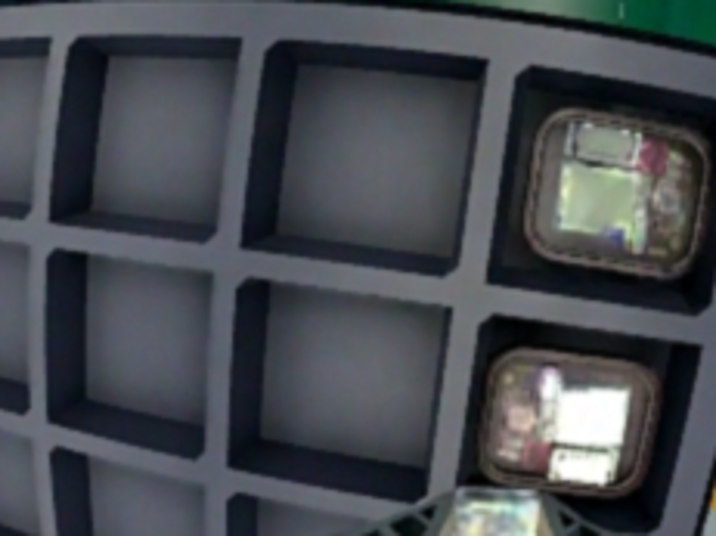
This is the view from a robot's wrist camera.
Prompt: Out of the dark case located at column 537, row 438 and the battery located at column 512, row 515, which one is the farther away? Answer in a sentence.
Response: The dark case is more distant.

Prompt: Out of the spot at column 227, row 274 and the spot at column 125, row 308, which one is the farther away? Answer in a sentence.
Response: The spot at column 125, row 308 is more distant.

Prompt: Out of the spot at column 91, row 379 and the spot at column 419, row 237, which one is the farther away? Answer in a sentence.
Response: The spot at column 91, row 379 is more distant.

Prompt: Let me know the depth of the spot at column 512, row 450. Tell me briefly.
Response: About 15.7 cm.

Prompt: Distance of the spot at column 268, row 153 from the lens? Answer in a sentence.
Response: The camera is 16.1 cm from the spot at column 268, row 153.

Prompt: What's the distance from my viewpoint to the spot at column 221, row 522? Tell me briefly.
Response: 16.7 cm, roughly.

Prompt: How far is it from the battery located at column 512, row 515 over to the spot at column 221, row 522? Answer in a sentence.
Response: It comes to 8.7 cm.

